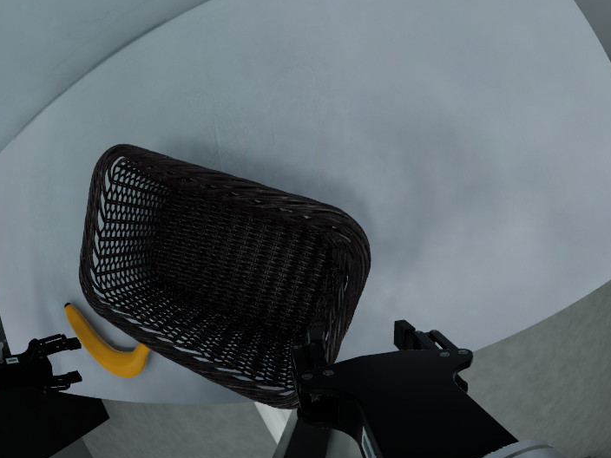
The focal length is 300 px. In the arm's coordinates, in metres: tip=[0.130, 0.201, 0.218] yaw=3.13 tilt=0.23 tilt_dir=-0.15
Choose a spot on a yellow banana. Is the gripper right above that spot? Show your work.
Yellow banana: at (105, 356)
Going straight down, the gripper lands at: (358, 294)
Error right in the picture ~ -0.364 m
Error up in the picture ~ -0.111 m
Picture right, in the arm's axes = (cos(yaw), sin(yaw)) = (cos(3.13), sin(3.13)) = (-1.000, 0.012)
Picture up, in the arm's axes = (-sin(yaw), cos(yaw)) = (-0.012, -1.000)
Move = error right * picture right + error up * picture up = -0.364 * (-1.000, 0.012) + (-0.111) * (-0.012, -1.000) = (0.365, 0.107) m
Goal = tip + move = (0.130, 0.201) + (0.365, 0.107) = (0.495, 0.308) m
Length of the move = sqrt(0.365**2 + 0.107**2) = 0.380 m
Lined up (within 0.02 m)? 0.380 >= 0.02, so no
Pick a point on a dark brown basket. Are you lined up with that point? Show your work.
Dark brown basket: at (239, 245)
Going straight down, the gripper lands at: (358, 294)
Error right in the picture ~ -0.133 m
Error up in the picture ~ 0.060 m
Picture right, in the arm's axes = (cos(yaw), sin(yaw)) = (cos(3.13), sin(3.13)) = (-1.000, 0.012)
Picture up, in the arm's axes = (-sin(yaw), cos(yaw)) = (-0.012, -1.000)
Move = error right * picture right + error up * picture up = -0.133 * (-1.000, 0.012) + 0.060 * (-0.012, -1.000) = (0.132, -0.062) m
Goal = tip + move = (0.130, 0.201) + (0.132, -0.062) = (0.262, 0.139) m
Length of the move = sqrt(0.132**2 + (-0.062)**2) = 0.146 m
Lined up (within 0.02 m)? 0.146 >= 0.02, so no
